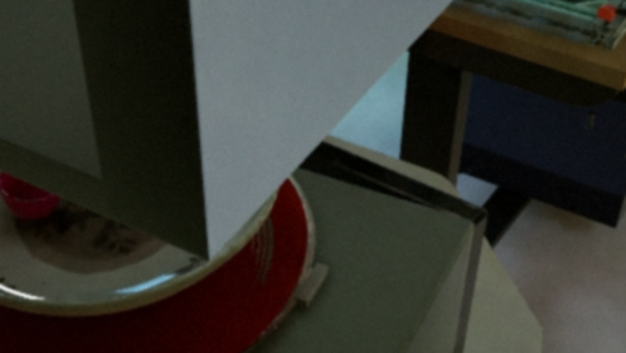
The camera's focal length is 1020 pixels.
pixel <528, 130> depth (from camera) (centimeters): 247.0
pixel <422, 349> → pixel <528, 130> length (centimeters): 166.2
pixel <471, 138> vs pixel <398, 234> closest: pixel <398, 234>
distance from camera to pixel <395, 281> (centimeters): 87.3
